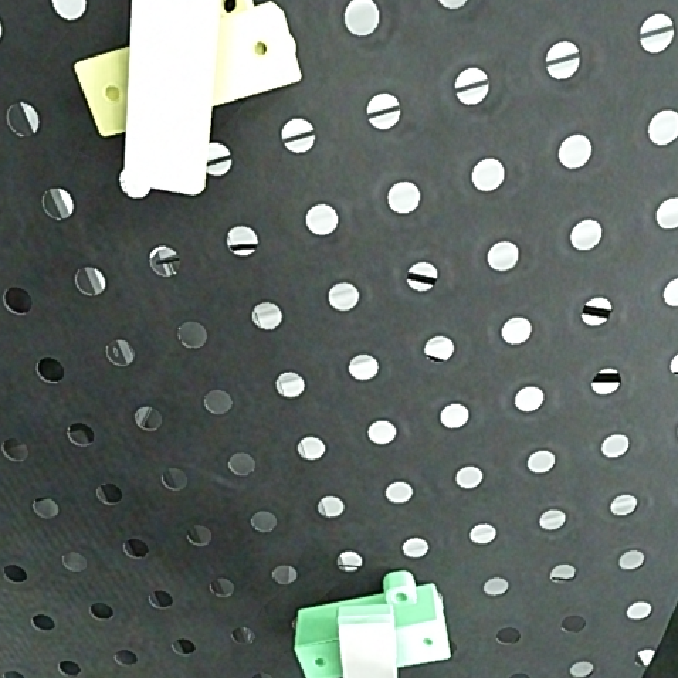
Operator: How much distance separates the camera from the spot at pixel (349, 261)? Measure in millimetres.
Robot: 129 millimeters
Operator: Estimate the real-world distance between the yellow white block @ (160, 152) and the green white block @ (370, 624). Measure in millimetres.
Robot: 103 millimeters
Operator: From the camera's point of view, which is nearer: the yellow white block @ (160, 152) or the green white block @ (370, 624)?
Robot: the yellow white block
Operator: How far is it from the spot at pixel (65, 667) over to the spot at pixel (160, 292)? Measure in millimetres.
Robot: 162 millimeters
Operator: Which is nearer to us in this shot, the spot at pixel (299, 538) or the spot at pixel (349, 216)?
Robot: the spot at pixel (349, 216)
